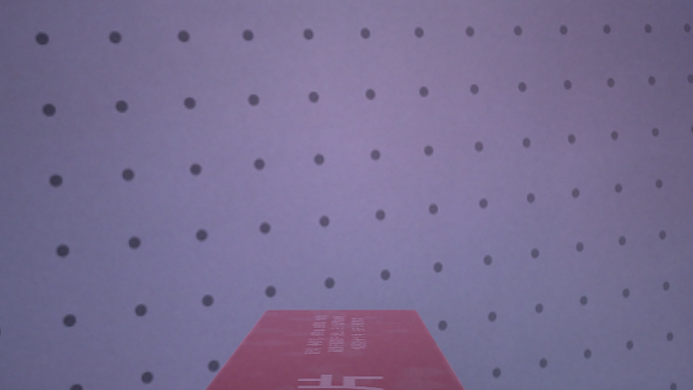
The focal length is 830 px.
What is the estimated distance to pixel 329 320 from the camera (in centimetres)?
17.8

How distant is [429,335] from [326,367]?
36mm

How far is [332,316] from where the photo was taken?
185 mm

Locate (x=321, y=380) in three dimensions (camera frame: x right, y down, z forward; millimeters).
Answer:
(-4, 27, 119)

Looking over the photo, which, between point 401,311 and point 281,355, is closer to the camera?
point 281,355

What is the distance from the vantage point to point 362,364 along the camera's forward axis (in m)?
0.13

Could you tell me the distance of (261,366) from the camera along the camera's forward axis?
130 millimetres

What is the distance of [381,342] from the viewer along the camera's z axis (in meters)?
0.15

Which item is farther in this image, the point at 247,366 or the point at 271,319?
the point at 271,319

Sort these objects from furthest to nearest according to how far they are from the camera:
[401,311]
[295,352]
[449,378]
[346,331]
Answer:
1. [401,311]
2. [346,331]
3. [295,352]
4. [449,378]

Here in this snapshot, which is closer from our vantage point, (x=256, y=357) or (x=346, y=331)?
(x=256, y=357)

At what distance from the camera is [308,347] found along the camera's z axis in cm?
14.6

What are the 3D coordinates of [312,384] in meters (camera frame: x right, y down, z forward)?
(-0.005, 0.027, 0.117)

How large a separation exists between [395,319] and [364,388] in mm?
67

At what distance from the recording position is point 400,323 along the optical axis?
0.17m

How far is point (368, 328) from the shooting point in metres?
0.17

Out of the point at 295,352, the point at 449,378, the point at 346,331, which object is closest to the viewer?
the point at 449,378

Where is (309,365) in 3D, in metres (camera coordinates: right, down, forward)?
(-0.006, 0.027, 0.130)

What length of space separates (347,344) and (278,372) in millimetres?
26

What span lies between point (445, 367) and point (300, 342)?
33mm

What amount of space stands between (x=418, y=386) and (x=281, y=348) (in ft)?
0.12

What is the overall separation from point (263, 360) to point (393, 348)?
2.5cm

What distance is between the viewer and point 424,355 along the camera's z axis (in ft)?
0.45
